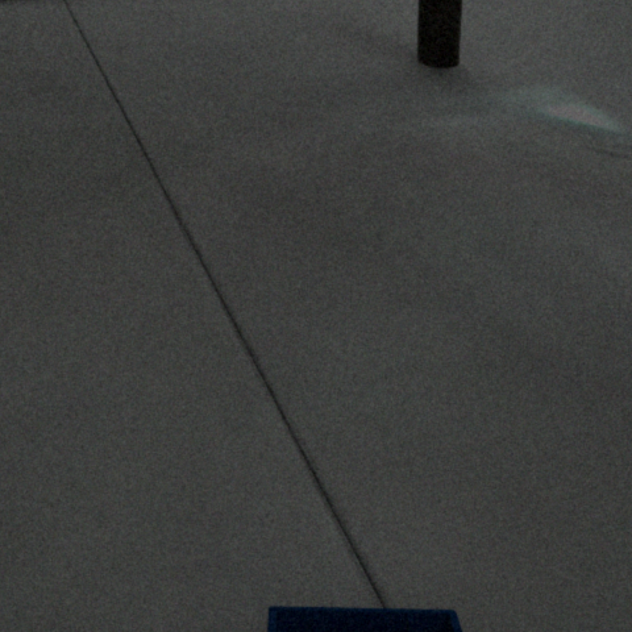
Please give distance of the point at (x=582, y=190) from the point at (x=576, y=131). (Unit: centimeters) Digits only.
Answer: 6.3
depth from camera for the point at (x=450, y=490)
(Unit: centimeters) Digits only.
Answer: 25.6
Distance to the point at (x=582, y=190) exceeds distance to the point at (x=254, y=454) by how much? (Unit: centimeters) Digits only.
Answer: 14.5
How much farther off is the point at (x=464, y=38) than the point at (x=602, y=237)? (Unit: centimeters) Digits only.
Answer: 18.9
